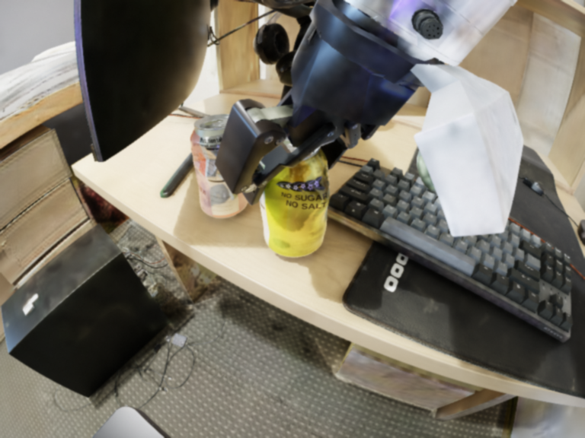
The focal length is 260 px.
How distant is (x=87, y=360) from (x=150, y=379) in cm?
26.1

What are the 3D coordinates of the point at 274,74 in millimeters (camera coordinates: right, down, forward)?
(-78, -631, 994)

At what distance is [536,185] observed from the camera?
38.3 cm

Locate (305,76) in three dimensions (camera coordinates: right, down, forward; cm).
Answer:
(0.7, -7.4, 11.9)

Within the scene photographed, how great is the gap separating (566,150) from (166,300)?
1642mm

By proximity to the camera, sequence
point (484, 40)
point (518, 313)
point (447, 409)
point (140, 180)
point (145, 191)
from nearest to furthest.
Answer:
point (518, 313), point (145, 191), point (140, 180), point (484, 40), point (447, 409)

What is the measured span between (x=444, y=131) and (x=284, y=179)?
5.87 inches

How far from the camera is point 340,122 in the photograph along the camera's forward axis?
0.546ft

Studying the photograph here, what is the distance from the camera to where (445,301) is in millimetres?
221

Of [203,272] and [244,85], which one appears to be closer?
[244,85]

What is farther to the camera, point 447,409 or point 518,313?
point 447,409

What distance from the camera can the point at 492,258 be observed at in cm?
22.5

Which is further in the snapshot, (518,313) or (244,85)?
(244,85)

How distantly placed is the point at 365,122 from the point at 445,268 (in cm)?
19.1

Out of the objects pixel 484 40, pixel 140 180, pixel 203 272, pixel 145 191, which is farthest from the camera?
pixel 203 272

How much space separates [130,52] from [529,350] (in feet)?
1.66

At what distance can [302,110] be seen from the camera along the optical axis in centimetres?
13.3

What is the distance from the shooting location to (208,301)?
1072mm

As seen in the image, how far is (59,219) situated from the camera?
890 mm

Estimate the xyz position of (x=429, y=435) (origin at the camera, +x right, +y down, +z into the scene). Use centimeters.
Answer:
(49.9, 79.1, 60.4)

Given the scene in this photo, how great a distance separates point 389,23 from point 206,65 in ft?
4.49

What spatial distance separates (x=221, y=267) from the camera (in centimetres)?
26.9

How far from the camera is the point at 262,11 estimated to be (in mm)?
828
